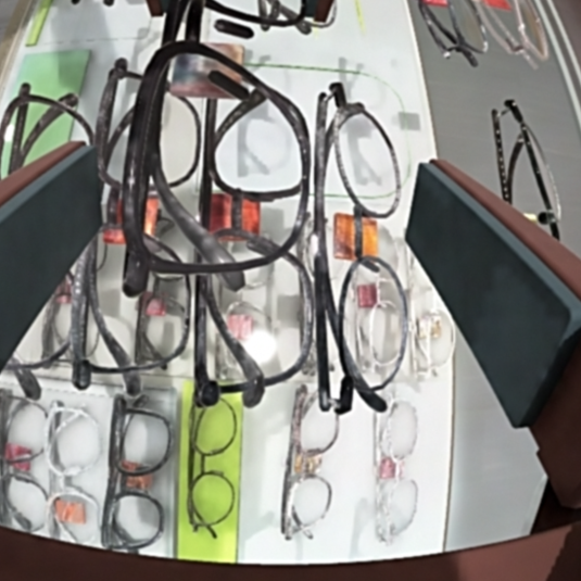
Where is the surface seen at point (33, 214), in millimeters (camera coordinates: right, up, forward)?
(-40, 11, 61)

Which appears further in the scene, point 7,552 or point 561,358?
point 561,358

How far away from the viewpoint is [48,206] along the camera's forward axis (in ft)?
0.219

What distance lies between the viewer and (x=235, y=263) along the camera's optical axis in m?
0.108

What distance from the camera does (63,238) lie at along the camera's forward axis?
0.245ft

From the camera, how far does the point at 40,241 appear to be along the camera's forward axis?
65 millimetres

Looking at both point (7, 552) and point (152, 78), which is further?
point (152, 78)

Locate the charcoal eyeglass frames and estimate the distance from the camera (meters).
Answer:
(460, 16), 0.215 meters

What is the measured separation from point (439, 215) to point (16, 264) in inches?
2.96

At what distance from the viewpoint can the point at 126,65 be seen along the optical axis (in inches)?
7.09

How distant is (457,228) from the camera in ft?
0.249

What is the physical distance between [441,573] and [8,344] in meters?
0.061

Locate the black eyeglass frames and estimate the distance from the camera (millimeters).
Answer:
(190, 148), 98 millimeters

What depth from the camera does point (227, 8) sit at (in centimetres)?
10.7

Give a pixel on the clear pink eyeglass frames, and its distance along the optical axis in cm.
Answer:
(525, 4), 22.2 cm

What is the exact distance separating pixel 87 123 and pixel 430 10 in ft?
0.706

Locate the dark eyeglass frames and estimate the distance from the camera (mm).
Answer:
(373, 348), 179 mm

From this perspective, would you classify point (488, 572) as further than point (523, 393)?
No

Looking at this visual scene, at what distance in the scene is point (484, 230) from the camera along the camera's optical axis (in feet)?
0.217

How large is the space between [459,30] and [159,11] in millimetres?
173

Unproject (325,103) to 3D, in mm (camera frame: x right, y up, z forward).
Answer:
(18, 87, 199)
